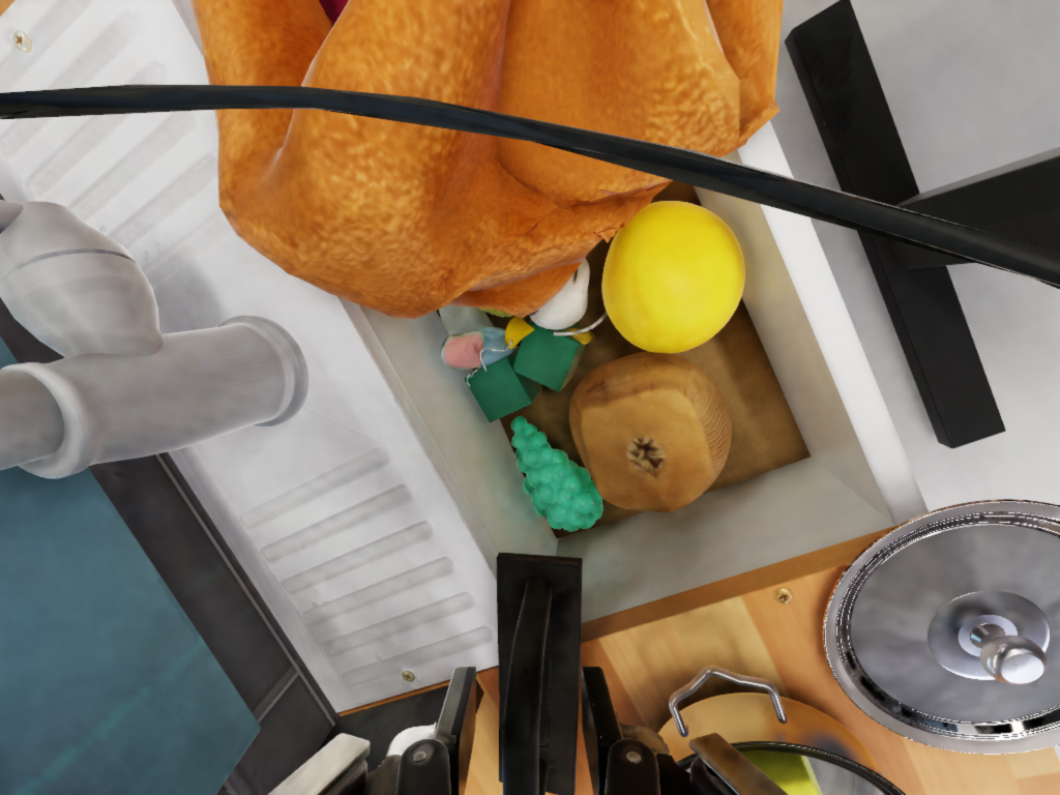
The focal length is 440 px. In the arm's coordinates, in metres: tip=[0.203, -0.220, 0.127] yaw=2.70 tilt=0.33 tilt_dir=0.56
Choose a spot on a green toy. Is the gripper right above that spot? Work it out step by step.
Green toy: pixel (554, 478)
Where the gripper would land: (542, 626)
Error right in the image ≈ -0.006 m (measured parallel to the ground, though from here the point appears right of the landing spot)
Error up in the image ≈ 0.031 m
Image right, in the arm's axes = (cos(yaw), sin(yaw)) = (cos(2.70), sin(2.70)) = (-0.904, 0.427)
Image up, in the arm's axes = (-sin(yaw), cos(yaw)) = (-0.427, -0.904)
Move = error right × image right + error up × image up = -0.006 × (-0.904, 0.427) + 0.031 × (-0.427, -0.904) = (-0.008, -0.031) m
Goal = tip + move = (0.203, -0.220) + (-0.008, -0.031) = (0.195, -0.251) m
Length of the move = √((-0.008)² + (-0.031)²) = 0.032 m
Lined up (within 0.02 m)? 0.032 ≥ 0.02, so no
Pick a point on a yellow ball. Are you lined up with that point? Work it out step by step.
Yellow ball: pixel (676, 304)
Where the gripper would land: (542, 626)
Error right in the image ≈ 0.048 m
Error up in the image ≈ 0.129 m
Image right, in the arm's axes = (cos(yaw), sin(yaw)) = (cos(2.70), sin(2.70)) = (-0.904, 0.427)
Image up, in the arm's axes = (-sin(yaw), cos(yaw)) = (-0.427, -0.904)
Move = error right × image right + error up × image up = 0.048 × (-0.904, 0.427) + 0.129 × (-0.427, -0.904) = (-0.098, -0.096) m
Goal = tip + move = (0.203, -0.220) + (-0.098, -0.096) = (0.105, -0.316) m
Length of the move = √((-0.098)² + (-0.096)²) = 0.137 m
Lined up (within 0.02 m)? 0.137 ≥ 0.02, so no
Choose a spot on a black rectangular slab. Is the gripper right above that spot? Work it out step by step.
Black rectangular slab: pixel (537, 597)
Where the gripper would land: (542, 626)
Error right in the image ≈ 0.000 m
Error up in the image ≈ 0.022 m
Image right, in the arm's axes = (cos(yaw), sin(yaw)) = (cos(2.70), sin(2.70)) = (-0.904, 0.427)
Image up, in the arm's axes = (-sin(yaw), cos(yaw)) = (-0.427, -0.904)
Move = error right × image right + error up × image up = 0.000 × (-0.904, 0.427) + 0.022 × (-0.427, -0.904) = (-0.009, -0.020) m
Goal = tip + move = (0.203, -0.220) + (-0.009, -0.020) = (0.194, -0.240) m
Length of the move = √((-0.009)² + (-0.020)²) = 0.022 m
Lined up (within 0.02 m)? 0.022 ≥ 0.02, so no
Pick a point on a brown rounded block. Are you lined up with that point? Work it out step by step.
Brown rounded block: pixel (634, 437)
Where the gripper would land: (542, 626)
Error right in the image ≈ 0.035 m
Error up in the image ≈ 0.069 m
Image right, in the arm's axes = (cos(yaw), sin(yaw)) = (cos(2.70), sin(2.70)) = (-0.904, 0.427)
Image up, in the arm's axes = (-sin(yaw), cos(yaw)) = (-0.427, -0.904)
Move = error right × image right + error up × image up = 0.035 × (-0.904, 0.427) + 0.069 × (-0.427, -0.904) = (-0.061, -0.047) m
Goal = tip + move = (0.203, -0.220) + (-0.061, -0.047) = (0.142, -0.267) m
Length of the move = √((-0.061)² + (-0.047)²) = 0.077 m
Lined up (within 0.02 m)? 0.077 ≥ 0.02, so no
